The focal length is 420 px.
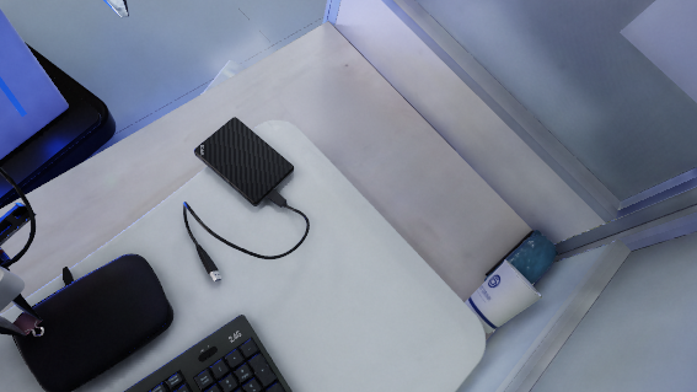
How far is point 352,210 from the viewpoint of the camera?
0.61 metres

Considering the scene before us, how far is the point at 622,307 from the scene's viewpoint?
18.12 inches

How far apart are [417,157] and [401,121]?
0.07 meters

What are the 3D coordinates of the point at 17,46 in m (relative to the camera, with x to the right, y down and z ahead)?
(-0.765, -0.347, 0.995)

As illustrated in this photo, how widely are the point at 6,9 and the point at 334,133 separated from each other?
4.957 ft

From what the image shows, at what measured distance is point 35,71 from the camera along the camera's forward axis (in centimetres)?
107.6

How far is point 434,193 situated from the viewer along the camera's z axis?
0.72 metres

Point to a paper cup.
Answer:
(497, 291)

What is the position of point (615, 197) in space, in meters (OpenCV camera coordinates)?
(0.371, 0.002, 0.586)

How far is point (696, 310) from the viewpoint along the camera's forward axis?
0.37 m

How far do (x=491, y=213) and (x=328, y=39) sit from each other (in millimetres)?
430

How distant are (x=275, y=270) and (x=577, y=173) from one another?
1.449 ft

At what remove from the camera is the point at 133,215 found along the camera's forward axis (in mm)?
609

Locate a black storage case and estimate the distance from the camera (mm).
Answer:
(128,297), 482 mm

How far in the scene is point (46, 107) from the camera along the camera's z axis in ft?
3.85

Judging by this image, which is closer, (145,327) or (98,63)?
(145,327)

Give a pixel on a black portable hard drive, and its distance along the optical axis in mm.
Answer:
(239, 160), 592 mm

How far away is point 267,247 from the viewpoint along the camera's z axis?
1.861 feet

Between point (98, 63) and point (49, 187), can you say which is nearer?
point (49, 187)

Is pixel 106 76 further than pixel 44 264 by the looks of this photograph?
Yes
